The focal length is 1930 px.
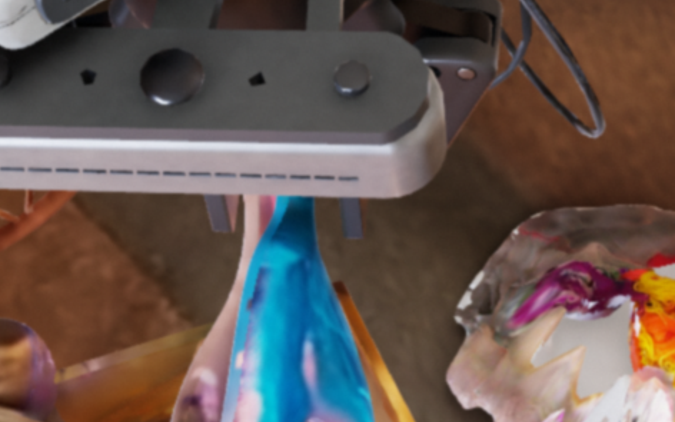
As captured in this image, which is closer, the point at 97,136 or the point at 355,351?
the point at 97,136

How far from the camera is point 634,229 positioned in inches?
54.08

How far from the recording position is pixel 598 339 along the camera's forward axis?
1.352 m

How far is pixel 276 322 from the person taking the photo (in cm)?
61.9

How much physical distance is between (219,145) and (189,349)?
225 mm

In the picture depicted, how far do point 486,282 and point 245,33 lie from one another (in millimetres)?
934

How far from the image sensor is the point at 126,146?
448mm

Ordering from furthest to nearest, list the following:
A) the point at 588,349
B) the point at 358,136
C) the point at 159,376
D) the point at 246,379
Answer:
the point at 588,349, the point at 159,376, the point at 246,379, the point at 358,136

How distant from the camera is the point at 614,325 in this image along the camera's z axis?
53.43 inches

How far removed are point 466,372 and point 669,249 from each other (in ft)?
0.564

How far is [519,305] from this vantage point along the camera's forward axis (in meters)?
1.331

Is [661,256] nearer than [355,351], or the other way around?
[355,351]

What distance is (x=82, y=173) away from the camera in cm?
46.1

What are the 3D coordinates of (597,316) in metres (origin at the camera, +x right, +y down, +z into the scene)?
(0.179, 0.073, 1.338)

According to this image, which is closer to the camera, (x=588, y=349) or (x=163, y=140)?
(x=163, y=140)

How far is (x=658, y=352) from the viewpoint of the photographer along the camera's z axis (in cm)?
126.2

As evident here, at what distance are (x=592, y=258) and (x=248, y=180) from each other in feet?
2.946

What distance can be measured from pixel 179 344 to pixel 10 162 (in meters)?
0.204

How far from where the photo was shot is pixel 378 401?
648 mm

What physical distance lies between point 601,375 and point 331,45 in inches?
36.54

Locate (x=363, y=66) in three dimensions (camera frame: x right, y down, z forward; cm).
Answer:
(0.6, -3.3, 43.7)

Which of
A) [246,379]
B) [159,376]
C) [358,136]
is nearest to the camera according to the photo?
[358,136]

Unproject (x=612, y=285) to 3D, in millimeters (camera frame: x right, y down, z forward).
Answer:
(185, 50, 1298)
